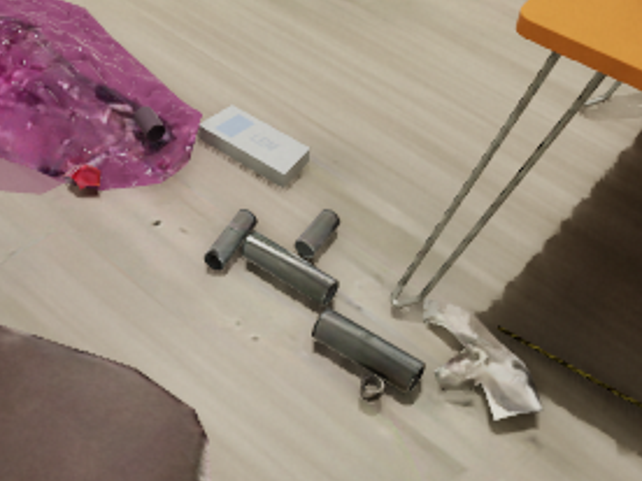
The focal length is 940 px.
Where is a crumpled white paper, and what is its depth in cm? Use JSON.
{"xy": [503, 372], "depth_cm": 73.5}
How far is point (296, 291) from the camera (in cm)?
82.8
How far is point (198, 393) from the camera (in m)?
0.765
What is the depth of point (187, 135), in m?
0.923
